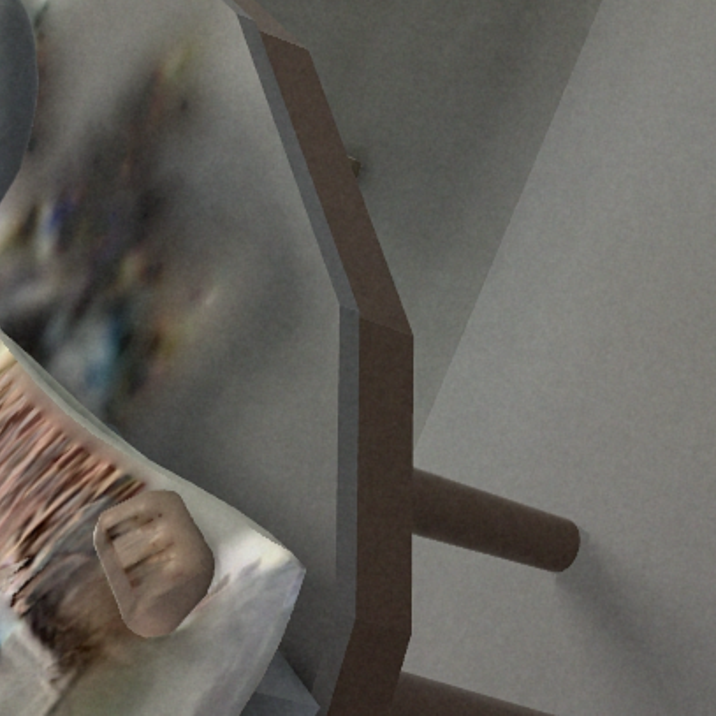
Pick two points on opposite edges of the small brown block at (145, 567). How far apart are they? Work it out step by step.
Real size ~ 3.7 cm
Edge pixels: (110, 586), (203, 539)
Size in the image = sqrt((203 - 110)**2 + (586 - 539)**2) = 104 px
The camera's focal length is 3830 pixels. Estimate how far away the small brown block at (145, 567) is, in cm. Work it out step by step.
Distance = focal length * real size / size in the image = 3830 * 3.7 / 104 = 136.3 cm
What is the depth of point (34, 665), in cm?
132.0
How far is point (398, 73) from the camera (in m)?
2.551
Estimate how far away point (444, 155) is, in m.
2.494
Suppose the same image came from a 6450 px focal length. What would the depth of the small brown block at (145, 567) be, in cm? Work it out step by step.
Distance = focal length * real size / size in the image = 6450 * 3.7 / 104 = 229.5 cm
